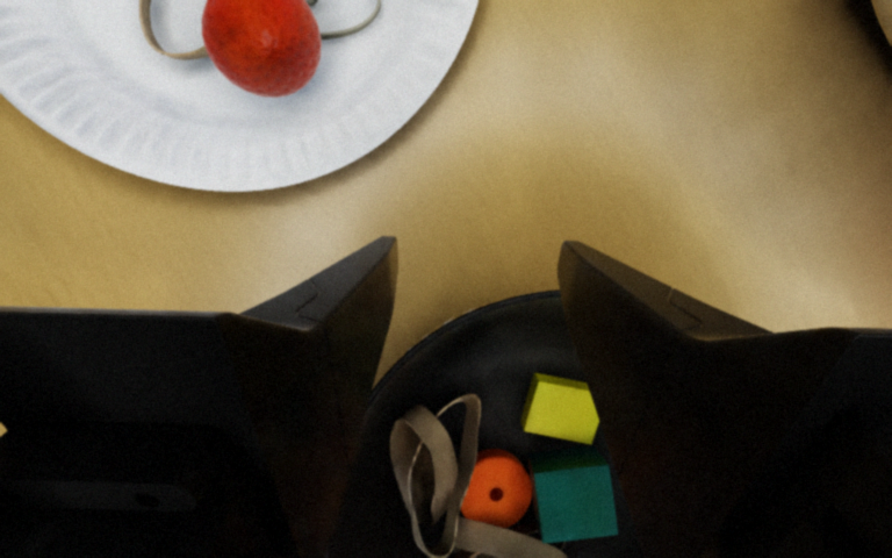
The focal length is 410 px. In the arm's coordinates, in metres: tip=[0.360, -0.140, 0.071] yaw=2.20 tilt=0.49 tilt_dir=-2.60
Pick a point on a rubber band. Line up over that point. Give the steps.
Rubber band: at (195, 55)
Where the gripper would land: (457, 253)
Gap right in the image ~ -0.117 m
Gap up in the image ~ 0.081 m
Image right, in the arm's axes = (cos(yaw), sin(yaw)) = (cos(2.20), sin(2.20)) = (-0.589, 0.808)
Image up, in the arm's axes = (-sin(yaw), cos(yaw)) = (-0.808, -0.589)
Move = gap right * image right + gap up * image up = -0.117 * (-0.589, 0.808) + 0.081 * (-0.808, -0.589) = (0.003, -0.142) m
New position = tip + move = (0.360, -0.140) + (0.003, -0.142) = (0.363, -0.282) m
Distance to move = sqrt(0.003**2 + (-0.142)**2) = 0.142 m
Lined up before the move (within 0.02 m)? 0.142 >= 0.02, so no
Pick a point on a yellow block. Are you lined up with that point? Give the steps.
Yellow block: at (569, 408)
Where the gripper would land: (457, 253)
Gap right in the image ~ 0.053 m
Gap up in the image ~ -0.070 m
Image right, in the arm's axes = (cos(yaw), sin(yaw)) = (cos(2.20), sin(2.20)) = (-0.589, 0.808)
Image up, in the arm's axes = (-sin(yaw), cos(yaw)) = (-0.808, -0.589)
Move = gap right * image right + gap up * image up = 0.053 * (-0.589, 0.808) + (-0.070) * (-0.808, -0.589) = (0.025, 0.084) m
New position = tip + move = (0.360, -0.140) + (0.025, 0.084) = (0.385, -0.056) m
Distance to move = sqrt(0.025**2 + 0.084**2) = 0.088 m
Lined up (within 0.02 m)? 0.088 >= 0.02, so no
